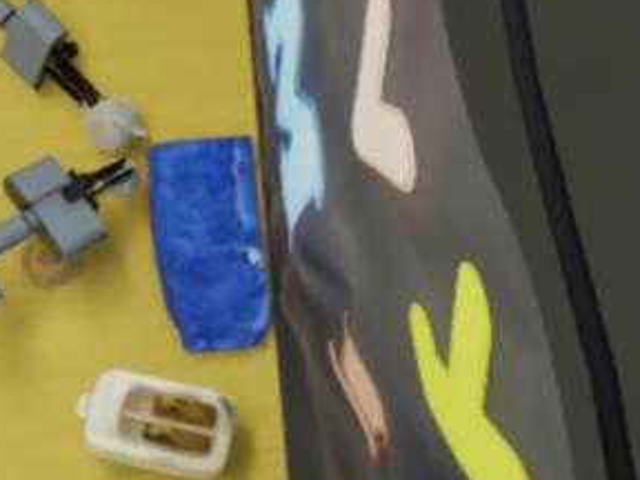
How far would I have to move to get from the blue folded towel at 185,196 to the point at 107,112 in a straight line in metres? 0.21
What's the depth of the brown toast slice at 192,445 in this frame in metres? 1.87
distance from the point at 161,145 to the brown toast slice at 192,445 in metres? 0.55
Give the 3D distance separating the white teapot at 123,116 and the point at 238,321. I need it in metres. 0.39
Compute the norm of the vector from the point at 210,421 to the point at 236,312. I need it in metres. 0.25
